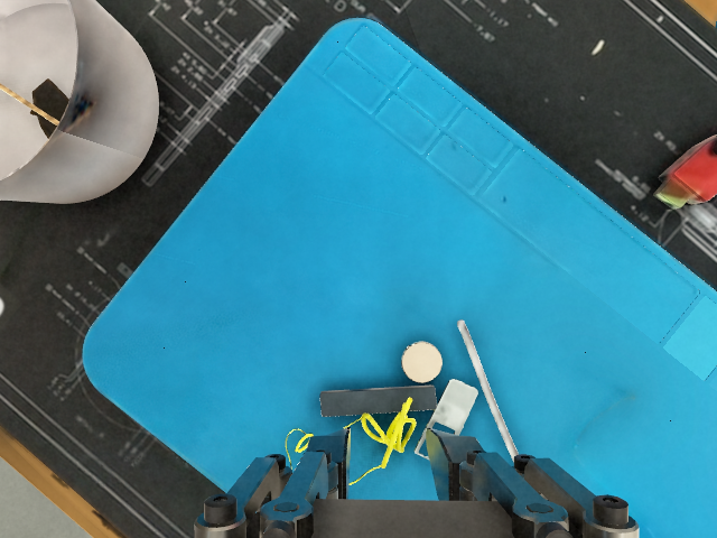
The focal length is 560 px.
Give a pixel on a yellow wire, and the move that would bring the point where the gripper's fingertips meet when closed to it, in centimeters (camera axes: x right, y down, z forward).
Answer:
(402, 415), offset (0.6, -0.7, 0.6)

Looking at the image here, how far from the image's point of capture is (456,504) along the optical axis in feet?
0.432

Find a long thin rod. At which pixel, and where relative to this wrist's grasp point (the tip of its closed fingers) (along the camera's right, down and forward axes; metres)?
(513, 454), offset (0.054, 0.012, 0.013)

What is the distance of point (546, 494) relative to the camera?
0.133 metres

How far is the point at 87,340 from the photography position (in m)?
0.244

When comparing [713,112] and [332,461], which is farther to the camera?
[713,112]

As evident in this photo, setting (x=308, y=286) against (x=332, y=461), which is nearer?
(x=332, y=461)

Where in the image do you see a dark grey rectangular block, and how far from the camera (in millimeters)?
(347, 407), 237 millimeters

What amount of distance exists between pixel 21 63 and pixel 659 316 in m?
0.290

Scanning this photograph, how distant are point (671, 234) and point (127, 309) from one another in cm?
24.0

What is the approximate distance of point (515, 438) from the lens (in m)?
0.241

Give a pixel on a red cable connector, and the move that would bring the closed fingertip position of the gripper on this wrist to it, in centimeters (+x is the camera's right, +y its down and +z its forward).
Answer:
[701, 170], offset (12.9, -10.8, 0.4)

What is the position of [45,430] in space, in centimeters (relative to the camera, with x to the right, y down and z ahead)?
(-13.9, 7.2, 24.6)

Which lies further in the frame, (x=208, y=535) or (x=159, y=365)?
(x=159, y=365)

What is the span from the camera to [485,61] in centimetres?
24.5

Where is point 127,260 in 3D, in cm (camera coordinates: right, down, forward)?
(-10.2, -0.4, 24.6)

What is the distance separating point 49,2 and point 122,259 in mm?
109

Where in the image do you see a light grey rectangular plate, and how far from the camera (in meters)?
[459, 406], 0.239 meters

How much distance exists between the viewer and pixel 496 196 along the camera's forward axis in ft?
0.795

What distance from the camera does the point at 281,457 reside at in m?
0.155

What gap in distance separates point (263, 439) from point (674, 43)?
0.250m

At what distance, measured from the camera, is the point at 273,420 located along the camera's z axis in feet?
0.796
